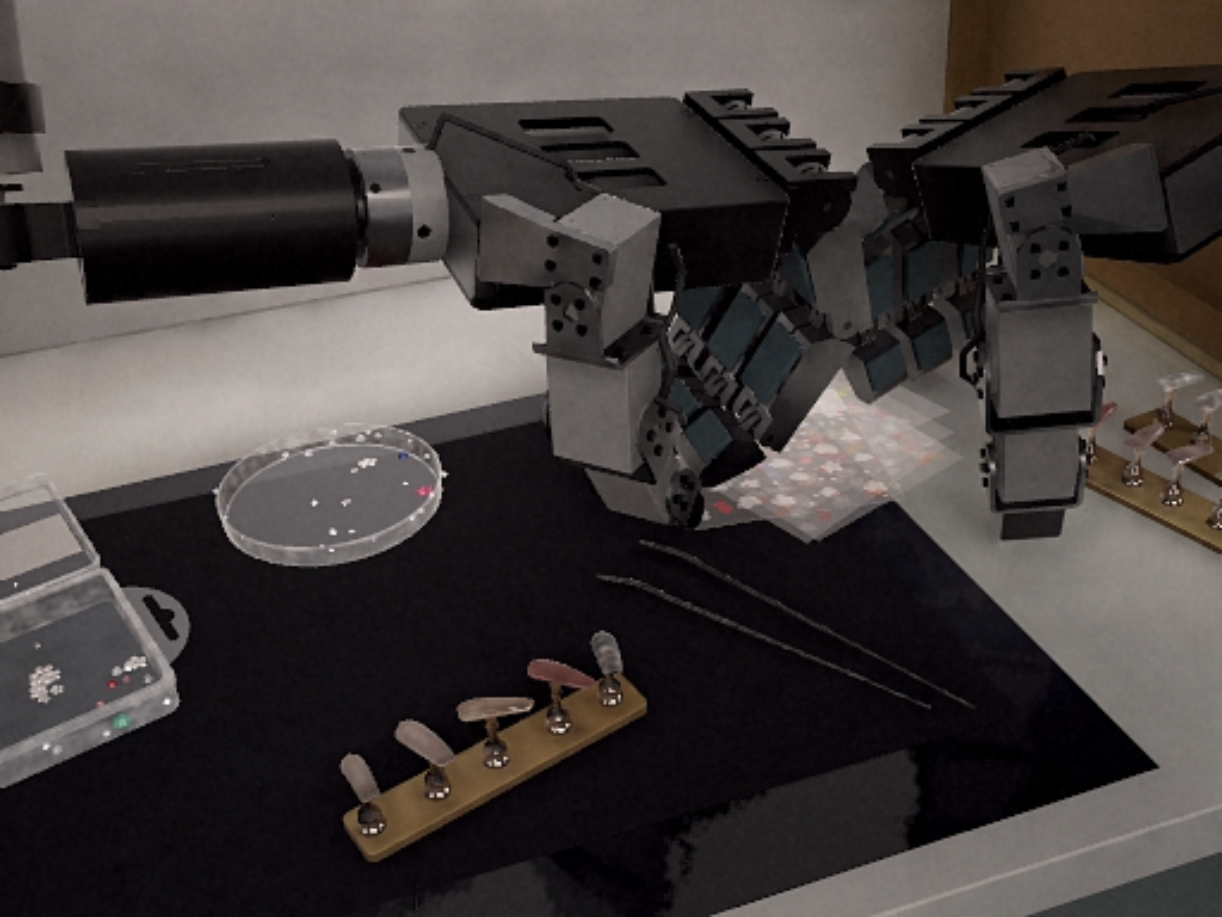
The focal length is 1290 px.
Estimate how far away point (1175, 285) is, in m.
0.72
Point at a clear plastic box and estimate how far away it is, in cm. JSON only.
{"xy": [39, 524], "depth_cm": 57.2}
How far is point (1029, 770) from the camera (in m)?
0.44
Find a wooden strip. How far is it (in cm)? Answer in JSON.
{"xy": [495, 767], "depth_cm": 44.5}
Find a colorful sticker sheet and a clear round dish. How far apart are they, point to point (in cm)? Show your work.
Colorful sticker sheet: at (915, 450), depth ≈ 60.7 cm
Clear round dish: at (258, 528), depth ≈ 57.6 cm
Gap in the image plane ≈ 30.2 cm
Depth gap = 60.7 - 57.6 = 3.1 cm
Distance = √(gap in the image plane² + depth gap²) = √(30.2² + 3.1²) = 30.4 cm
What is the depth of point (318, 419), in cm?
65.9
